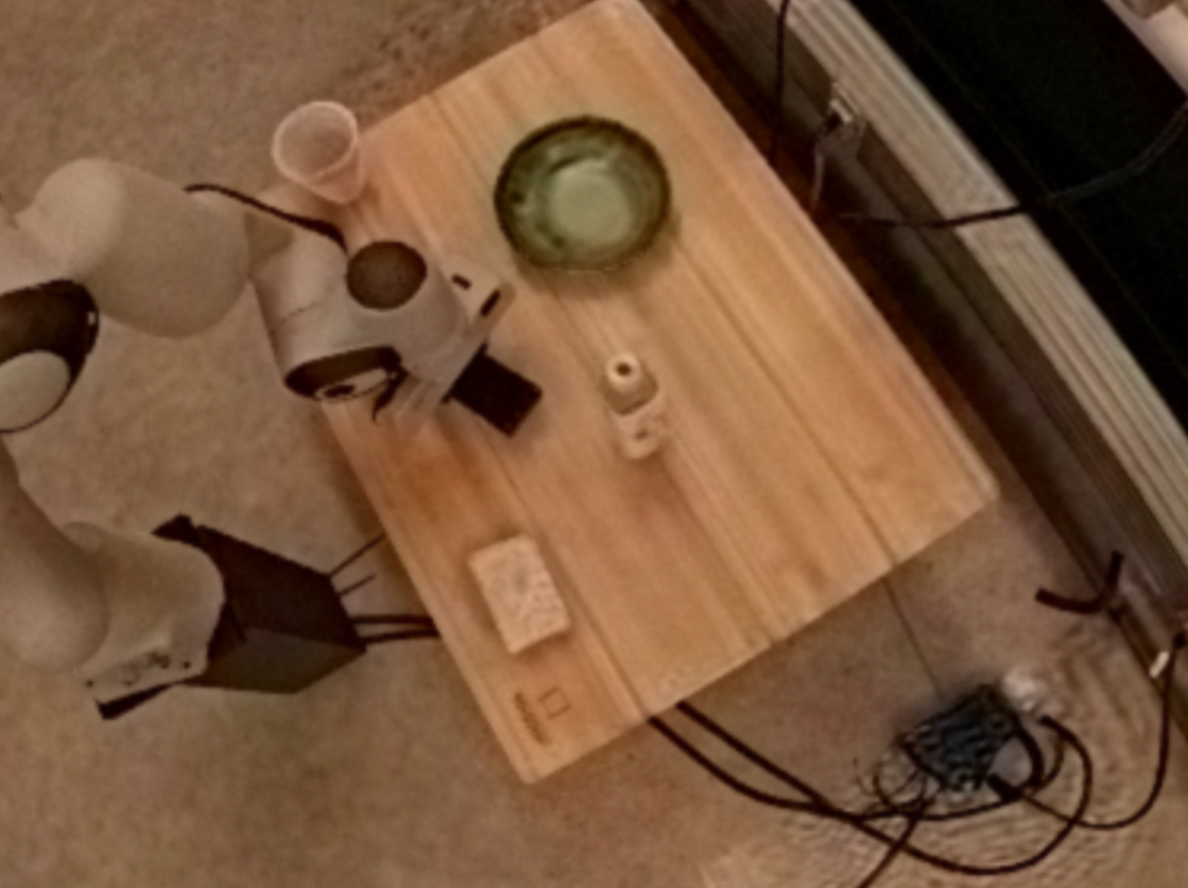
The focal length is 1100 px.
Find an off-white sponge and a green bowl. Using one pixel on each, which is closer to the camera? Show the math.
Off-white sponge: at (530, 587), depth ≈ 113.7 cm
Green bowl: at (568, 176), depth ≈ 130.0 cm
Comparison: 113.7 < 130.0
Closer: off-white sponge
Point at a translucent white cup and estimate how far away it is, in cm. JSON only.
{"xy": [320, 148], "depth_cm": 133.5}
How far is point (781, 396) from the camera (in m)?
1.178
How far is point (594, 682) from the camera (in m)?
1.117
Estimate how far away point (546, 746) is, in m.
1.104
